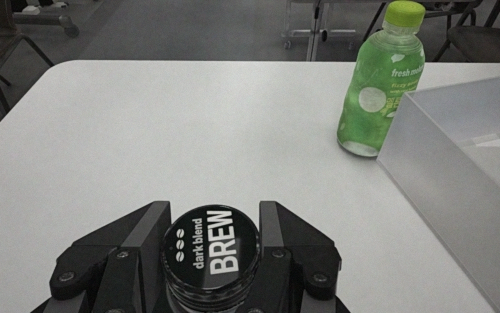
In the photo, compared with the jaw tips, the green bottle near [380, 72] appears higher.
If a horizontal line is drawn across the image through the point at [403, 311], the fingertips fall above it.
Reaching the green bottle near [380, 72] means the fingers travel 131 millimetres to the right, 64 millimetres up and 174 millimetres forward.
